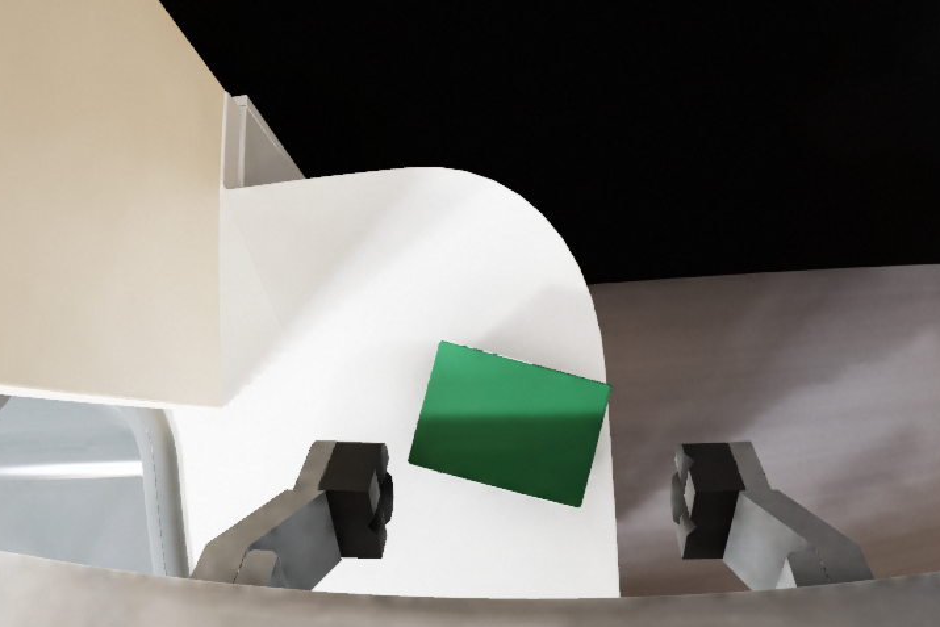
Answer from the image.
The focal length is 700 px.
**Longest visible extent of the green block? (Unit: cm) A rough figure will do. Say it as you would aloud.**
four centimetres

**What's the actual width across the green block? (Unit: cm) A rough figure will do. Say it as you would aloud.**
three centimetres

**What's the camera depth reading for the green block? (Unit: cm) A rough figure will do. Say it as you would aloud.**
fourteen centimetres

